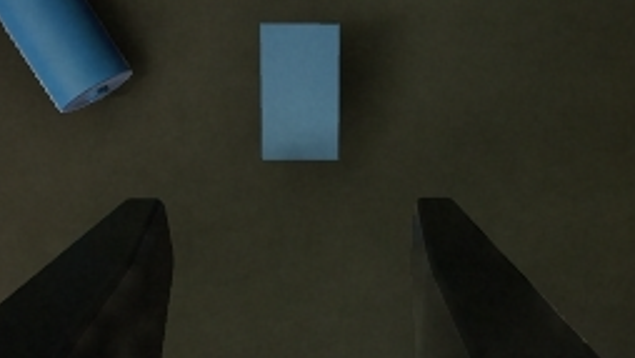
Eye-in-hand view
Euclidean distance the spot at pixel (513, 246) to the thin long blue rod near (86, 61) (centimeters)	8.7
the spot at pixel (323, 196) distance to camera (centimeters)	14.5
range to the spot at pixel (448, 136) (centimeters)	14.3
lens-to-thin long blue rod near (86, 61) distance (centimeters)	12.9
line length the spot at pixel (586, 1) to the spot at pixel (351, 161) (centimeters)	5.4
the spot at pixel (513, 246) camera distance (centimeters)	14.5
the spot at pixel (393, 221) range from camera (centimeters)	14.5
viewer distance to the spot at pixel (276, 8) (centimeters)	14.1
